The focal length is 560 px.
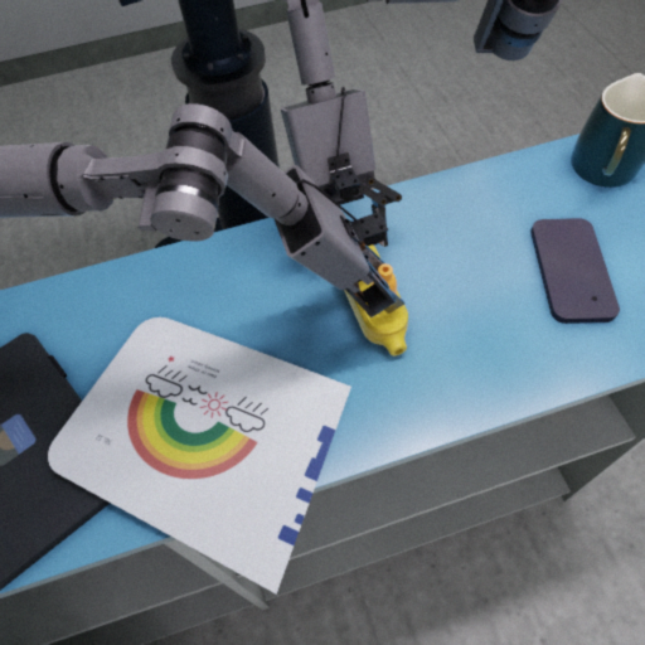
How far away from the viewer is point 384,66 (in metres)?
2.396

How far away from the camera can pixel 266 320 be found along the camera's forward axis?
74.0cm

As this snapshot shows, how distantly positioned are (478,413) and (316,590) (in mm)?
890

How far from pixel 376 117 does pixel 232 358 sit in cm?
177.5

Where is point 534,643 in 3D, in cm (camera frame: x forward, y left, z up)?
(126.9, -47.7, -72.0)

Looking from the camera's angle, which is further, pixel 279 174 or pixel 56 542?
pixel 56 542

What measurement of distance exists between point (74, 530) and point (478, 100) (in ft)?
7.135

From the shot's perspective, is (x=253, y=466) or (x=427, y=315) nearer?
(x=253, y=466)

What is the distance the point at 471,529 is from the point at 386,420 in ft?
2.930

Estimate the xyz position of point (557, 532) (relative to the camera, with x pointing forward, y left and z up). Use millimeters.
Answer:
(1389, -578, -516)

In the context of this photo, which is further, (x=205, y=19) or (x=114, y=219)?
(x=114, y=219)

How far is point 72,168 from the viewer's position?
0.422m

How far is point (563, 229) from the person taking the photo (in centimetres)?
78.1

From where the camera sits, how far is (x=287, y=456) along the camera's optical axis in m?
0.637

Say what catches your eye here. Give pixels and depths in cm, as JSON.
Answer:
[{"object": "purple phone", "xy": [583, 273], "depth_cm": 74.0}, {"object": "white rainbow sheet", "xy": [224, 412], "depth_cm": 66.2}]

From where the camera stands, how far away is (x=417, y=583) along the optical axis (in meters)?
1.343

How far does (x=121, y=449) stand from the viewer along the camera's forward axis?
63.9 cm

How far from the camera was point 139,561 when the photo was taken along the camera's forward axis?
3.217ft
